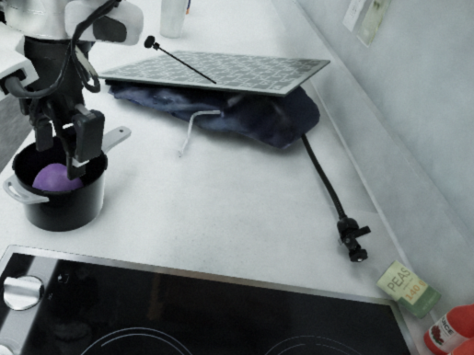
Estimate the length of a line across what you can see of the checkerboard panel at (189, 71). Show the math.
Real size ≈ 42.0 cm
Edge pixels: (116, 66), (307, 79)
Size in pixels = sqrt((307 - 116)^2 + (79 - 66)^2) = 191 px
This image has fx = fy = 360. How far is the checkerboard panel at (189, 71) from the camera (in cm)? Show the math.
Depth = focal length * real size / size in pixels = 360 * 42.0 / 191 = 79.2 cm
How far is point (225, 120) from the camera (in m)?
0.679
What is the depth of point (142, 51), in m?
0.994
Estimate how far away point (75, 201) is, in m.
0.445
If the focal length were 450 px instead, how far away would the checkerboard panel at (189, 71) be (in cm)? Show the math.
Depth = focal length * real size / size in pixels = 450 * 42.0 / 191 = 99.0 cm
